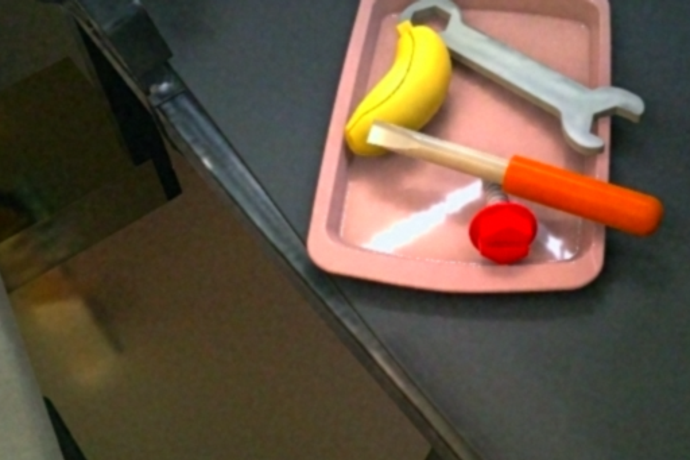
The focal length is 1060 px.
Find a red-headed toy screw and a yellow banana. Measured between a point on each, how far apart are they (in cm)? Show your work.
Red-headed toy screw: pixel (503, 231), depth ≈ 51.1 cm
Yellow banana: pixel (395, 104), depth ≈ 55.8 cm
Gap in the image plane ≈ 8.6 cm
Depth gap = 55.8 - 51.1 = 4.7 cm
Distance = √(gap in the image plane² + depth gap²) = √(8.6² + 4.7²) = 9.8 cm
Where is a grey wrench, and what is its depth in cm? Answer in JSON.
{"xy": [570, 108], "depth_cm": 57.1}
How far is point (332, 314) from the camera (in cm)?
52.9
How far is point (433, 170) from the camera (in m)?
0.572
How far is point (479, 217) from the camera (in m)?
0.518
